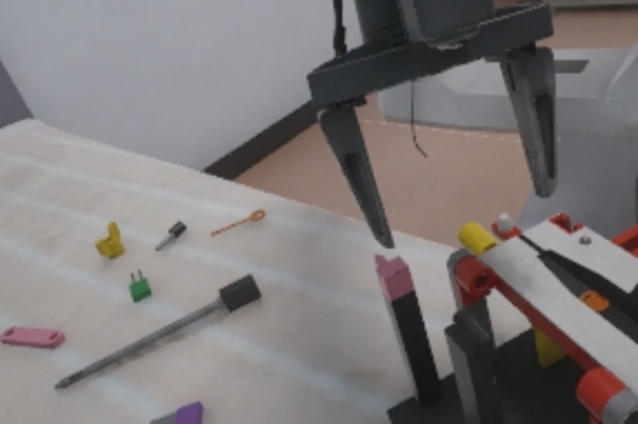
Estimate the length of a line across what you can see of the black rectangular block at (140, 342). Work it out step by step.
True size ≈ 18.8 cm
Opposite edges: (53, 386), (257, 284)
Size in pixels = √((257 − 53)² + (386 − 284)²) = 228 px
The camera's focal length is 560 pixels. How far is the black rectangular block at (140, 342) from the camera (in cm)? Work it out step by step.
Depth = focal length × true size ÷ size in pixels = 560 × 18.8 ÷ 228 = 46.2 cm
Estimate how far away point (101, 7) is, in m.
1.368
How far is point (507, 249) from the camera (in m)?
0.341
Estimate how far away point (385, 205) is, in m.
1.379
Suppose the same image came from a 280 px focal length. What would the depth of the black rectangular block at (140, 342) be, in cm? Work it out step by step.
Depth = focal length × true size ÷ size in pixels = 280 × 18.8 ÷ 228 = 23.1 cm
